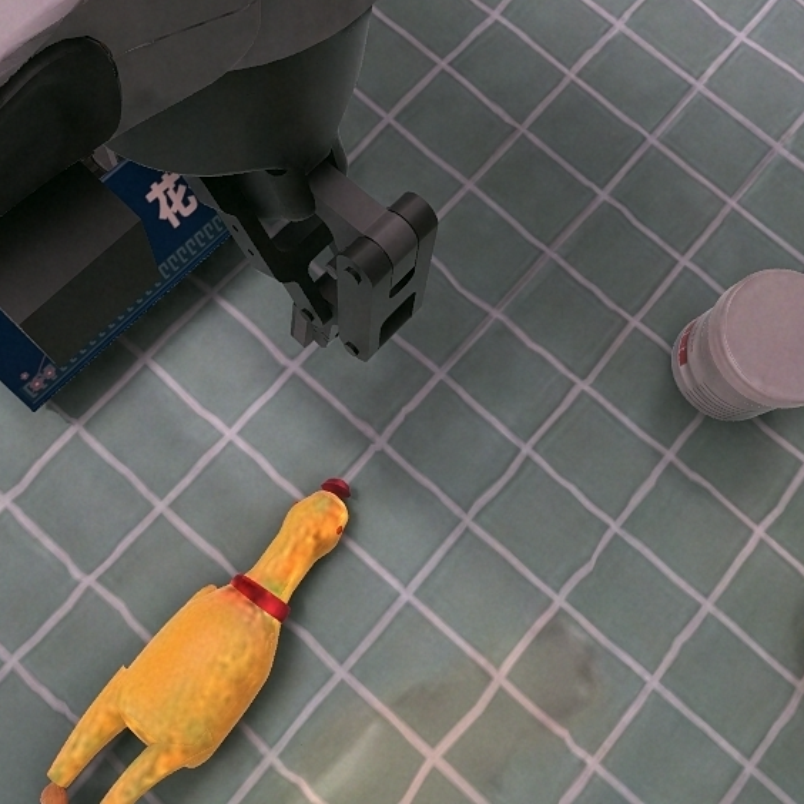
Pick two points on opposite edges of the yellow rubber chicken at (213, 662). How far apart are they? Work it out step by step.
Actual size ≈ 4.1 cm
Edges: (170, 620), (252, 701)
Apparent size = √((252 − 170)² + (701 − 620)²) = 115 px
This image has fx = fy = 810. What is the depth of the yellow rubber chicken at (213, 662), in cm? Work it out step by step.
Distance from the camera = focal length × actual size ÷ apparent size = 810 × 4.1 ÷ 115 = 28.9 cm
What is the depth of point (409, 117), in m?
0.373
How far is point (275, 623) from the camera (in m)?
0.298
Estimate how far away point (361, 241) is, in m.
0.193
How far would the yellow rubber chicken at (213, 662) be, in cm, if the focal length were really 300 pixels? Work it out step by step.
Distance from the camera = focal length × actual size ÷ apparent size = 300 × 4.1 ÷ 115 = 10.7 cm
